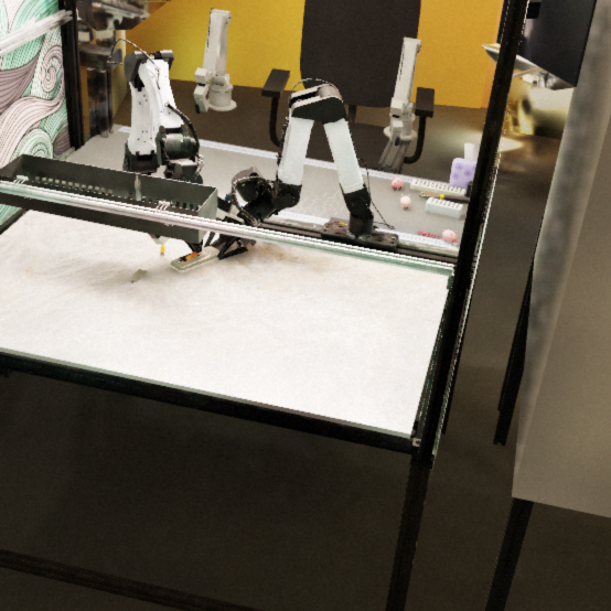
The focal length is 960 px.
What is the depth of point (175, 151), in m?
2.225
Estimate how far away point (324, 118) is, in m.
2.281
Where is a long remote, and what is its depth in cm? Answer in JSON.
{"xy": [416, 185], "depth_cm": 281.9}
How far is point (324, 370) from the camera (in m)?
2.032
